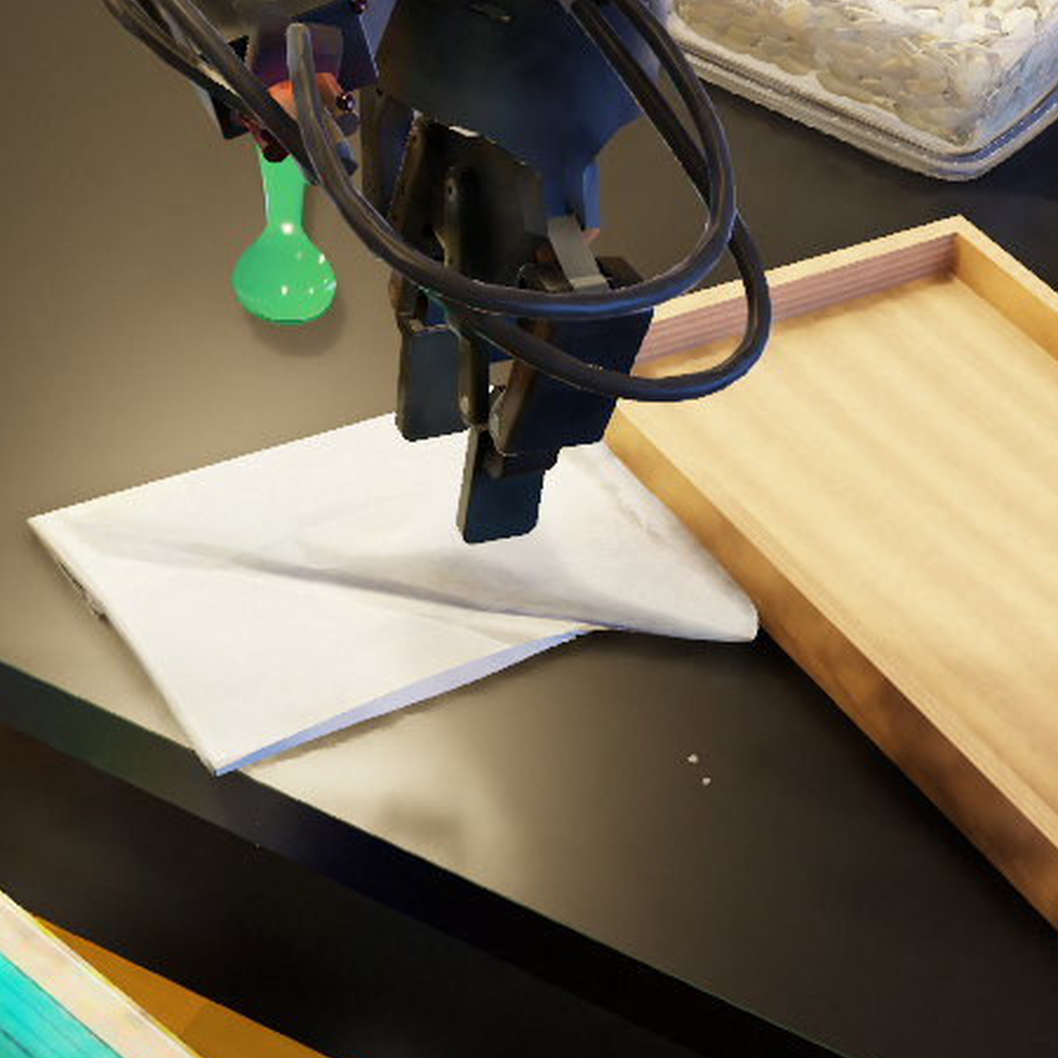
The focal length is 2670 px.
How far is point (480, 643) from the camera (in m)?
0.786
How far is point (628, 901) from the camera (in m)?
0.719
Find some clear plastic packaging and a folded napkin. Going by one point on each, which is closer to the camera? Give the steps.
Clear plastic packaging: at (859, 125), depth: about 104.6 cm
Folded napkin: at (363, 586), depth: about 79.5 cm
Comparison: 79.5 < 104.6
Answer: folded napkin
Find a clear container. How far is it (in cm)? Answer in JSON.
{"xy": [929, 88], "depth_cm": 102.7}
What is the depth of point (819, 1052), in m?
0.690
